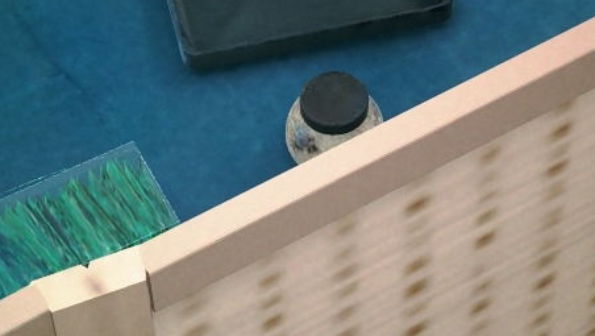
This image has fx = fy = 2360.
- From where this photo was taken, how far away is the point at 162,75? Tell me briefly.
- Depth: 235 cm.
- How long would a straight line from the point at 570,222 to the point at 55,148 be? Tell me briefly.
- They're about 118 cm apart.
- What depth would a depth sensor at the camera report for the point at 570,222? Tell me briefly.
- Roughly 118 cm from the viewpoint.
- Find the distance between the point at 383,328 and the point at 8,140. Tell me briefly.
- Best guess: 120 cm.
